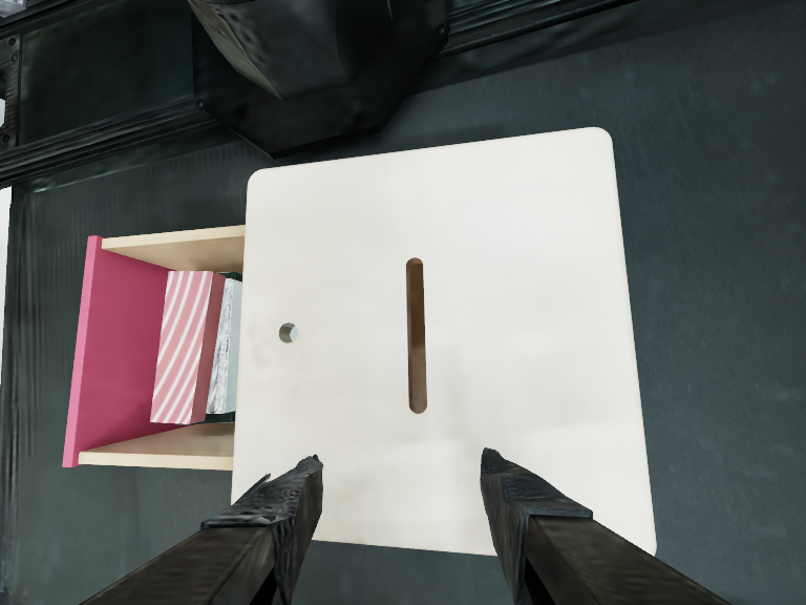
> Along the gripper's forward direction, how far do the fingertips have left to the toy tuna slice at x=179, y=362? A rough figure will do.
8 cm along the approach axis.
> Along the gripper's forward direction, how far do the fingertips have left to pixel x=200, y=217? A rough figure will do.
22 cm along the approach axis.
> Along the gripper's forward direction, how far do the fingertips have left to pixel x=128, y=321? A rough figure will do.
11 cm along the approach axis.
